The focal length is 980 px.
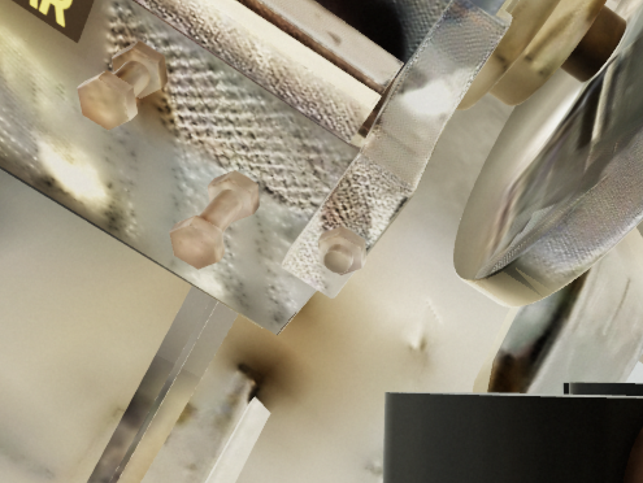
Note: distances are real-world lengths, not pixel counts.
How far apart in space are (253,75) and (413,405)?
0.492 metres

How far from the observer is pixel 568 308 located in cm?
114.0

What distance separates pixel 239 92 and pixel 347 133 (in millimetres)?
61

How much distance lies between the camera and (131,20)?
526mm

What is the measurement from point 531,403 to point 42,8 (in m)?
0.541

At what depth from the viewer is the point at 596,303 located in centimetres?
114.0

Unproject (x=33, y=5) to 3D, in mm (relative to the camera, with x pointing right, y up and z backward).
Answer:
(-152, 125, -543)

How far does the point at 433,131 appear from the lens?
1.864ft

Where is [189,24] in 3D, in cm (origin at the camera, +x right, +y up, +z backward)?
(-6.7, 11.2, -51.8)

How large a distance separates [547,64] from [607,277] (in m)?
0.458

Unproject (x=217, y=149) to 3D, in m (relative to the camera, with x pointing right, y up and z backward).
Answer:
(-0.058, 0.051, -0.564)

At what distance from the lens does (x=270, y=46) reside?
512 mm

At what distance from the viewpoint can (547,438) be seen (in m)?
0.040

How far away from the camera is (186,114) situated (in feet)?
1.821

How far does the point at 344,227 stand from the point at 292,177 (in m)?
0.041

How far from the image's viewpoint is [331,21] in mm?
593

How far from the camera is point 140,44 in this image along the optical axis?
1.729 feet
